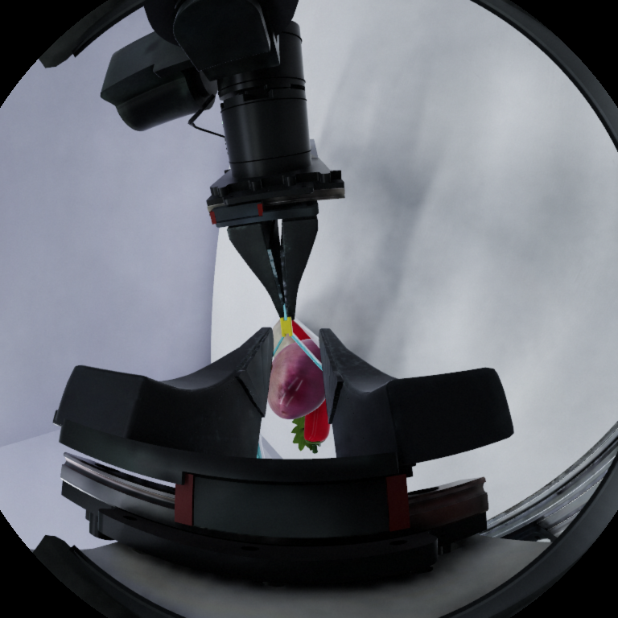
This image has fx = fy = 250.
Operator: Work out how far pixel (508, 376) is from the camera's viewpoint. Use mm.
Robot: It's 191 mm away.
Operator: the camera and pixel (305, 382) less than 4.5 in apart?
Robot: No.
